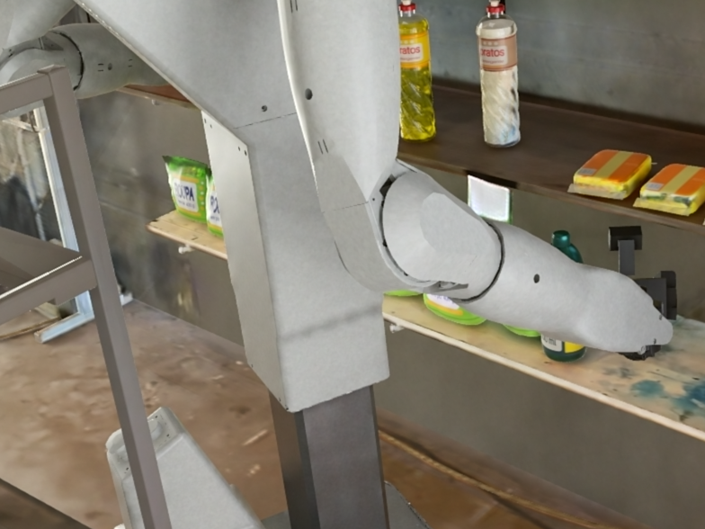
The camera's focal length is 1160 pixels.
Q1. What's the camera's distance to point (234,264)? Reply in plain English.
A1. Depth: 1.60 meters.

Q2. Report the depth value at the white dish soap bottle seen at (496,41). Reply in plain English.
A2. I'd say 1.81 meters.

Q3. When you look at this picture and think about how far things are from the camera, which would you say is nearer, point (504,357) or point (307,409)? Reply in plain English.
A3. Point (307,409) is closer to the camera.

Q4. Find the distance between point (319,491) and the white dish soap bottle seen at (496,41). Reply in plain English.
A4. Somewhere around 0.74 meters.

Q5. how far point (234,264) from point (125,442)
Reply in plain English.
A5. They're about 0.39 meters apart.

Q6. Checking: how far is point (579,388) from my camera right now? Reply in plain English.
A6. Around 1.85 meters.

